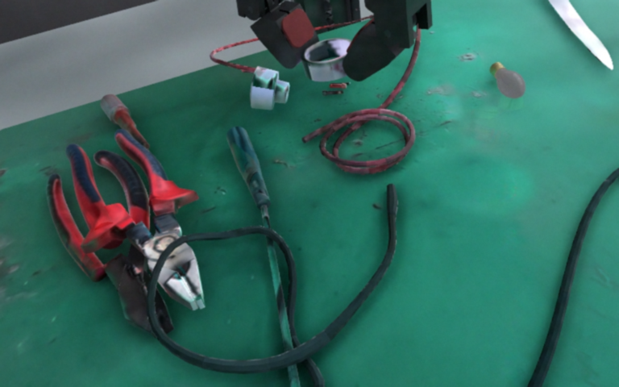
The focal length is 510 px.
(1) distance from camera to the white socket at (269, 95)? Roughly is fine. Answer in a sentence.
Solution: The camera is 18 inches from the white socket at (269, 95).
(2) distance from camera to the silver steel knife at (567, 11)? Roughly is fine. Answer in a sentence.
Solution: The camera is 21 inches from the silver steel knife at (567, 11).
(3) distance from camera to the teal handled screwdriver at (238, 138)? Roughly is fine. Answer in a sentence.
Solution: The camera is 17 inches from the teal handled screwdriver at (238, 138).
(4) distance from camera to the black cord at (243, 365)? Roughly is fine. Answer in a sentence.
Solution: The camera is 11 inches from the black cord at (243, 365).
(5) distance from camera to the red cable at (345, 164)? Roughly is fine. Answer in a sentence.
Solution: The camera is 16 inches from the red cable at (345, 164).
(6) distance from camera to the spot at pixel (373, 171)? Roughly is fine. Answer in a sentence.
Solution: The camera is 16 inches from the spot at pixel (373, 171).
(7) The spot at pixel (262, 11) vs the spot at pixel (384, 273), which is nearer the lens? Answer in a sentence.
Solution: That would be the spot at pixel (384, 273).
